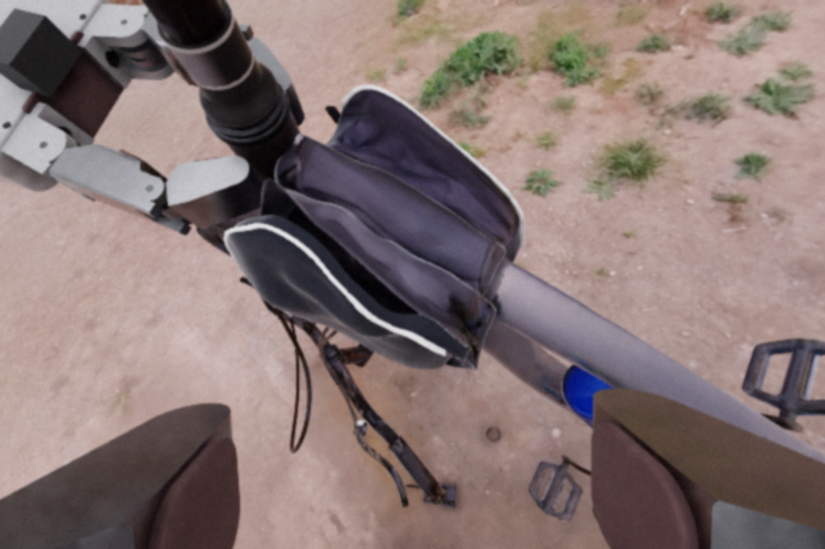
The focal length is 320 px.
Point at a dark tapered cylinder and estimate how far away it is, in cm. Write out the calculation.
Location: (262, 94)
Edge pixels: (204, 110), (273, 74)
Size in the image = √((273 − 204)² + (110 − 74)²) = 78 px
True size ≈ 4.4 cm
Depth = focal length × true size ÷ size in the image = 320 × 4.4 ÷ 78 = 18.1 cm
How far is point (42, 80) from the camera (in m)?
0.208
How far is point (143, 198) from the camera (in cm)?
19.7
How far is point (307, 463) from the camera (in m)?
0.940
